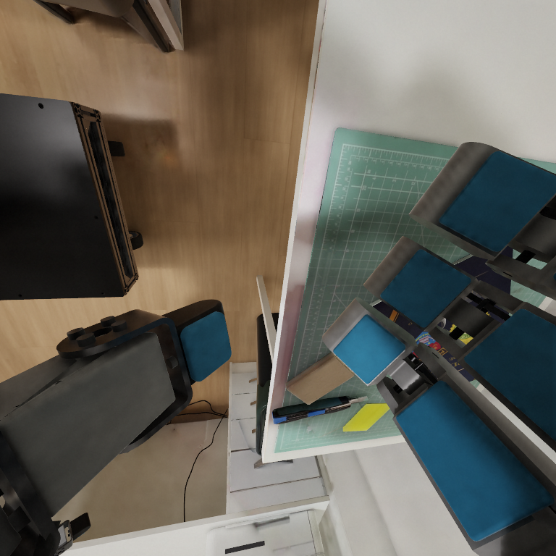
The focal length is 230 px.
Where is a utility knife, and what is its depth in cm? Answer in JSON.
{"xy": [307, 410], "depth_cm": 42.4}
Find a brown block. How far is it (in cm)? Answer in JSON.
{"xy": [326, 374], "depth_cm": 38.8}
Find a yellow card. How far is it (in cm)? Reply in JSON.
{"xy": [368, 413], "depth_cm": 49.1}
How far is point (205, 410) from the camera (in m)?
1.66
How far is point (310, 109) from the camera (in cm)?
22.2
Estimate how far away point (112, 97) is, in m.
0.79
